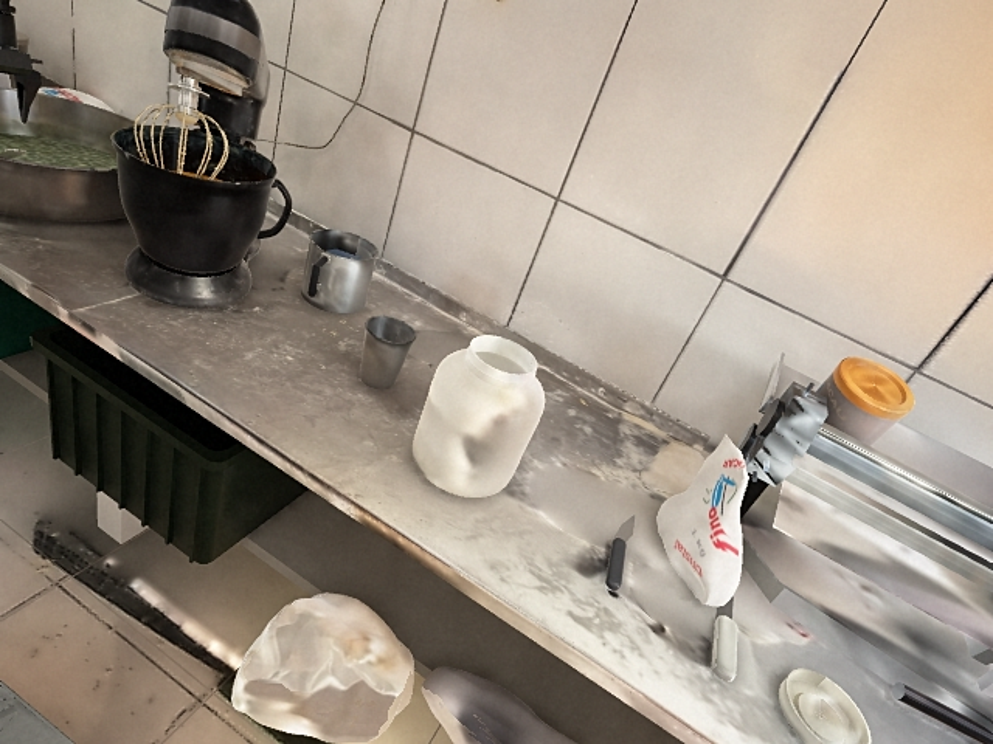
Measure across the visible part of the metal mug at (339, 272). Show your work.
Actual span ≈ 11.6 cm
Opposite edges: (305, 263), (370, 280)
Apparent span = √((370 − 305)² + (280 − 263)²) = 67 px
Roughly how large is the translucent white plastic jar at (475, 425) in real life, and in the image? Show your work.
Actual span ≈ 21.8 cm
Opposite edges: (451, 492), (508, 339)
Apparent span = √((508 − 451)² + (492 − 339)²) = 163 px
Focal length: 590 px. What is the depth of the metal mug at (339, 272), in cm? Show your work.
Distance = focal length × actual span / apparent span = 590 × 11.6 / 67 = 102.1 cm
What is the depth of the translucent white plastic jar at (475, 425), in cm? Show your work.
Distance = focal length × actual span / apparent span = 590 × 21.8 / 163 = 78.9 cm
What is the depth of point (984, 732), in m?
0.73
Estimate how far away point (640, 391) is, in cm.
113.6
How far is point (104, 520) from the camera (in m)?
1.55
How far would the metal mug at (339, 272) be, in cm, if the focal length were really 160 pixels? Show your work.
Distance = focal length × actual span / apparent span = 160 × 11.6 / 67 = 27.7 cm
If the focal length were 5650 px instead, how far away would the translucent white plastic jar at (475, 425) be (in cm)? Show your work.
Distance = focal length × actual span / apparent span = 5650 × 21.8 / 163 = 755.6 cm
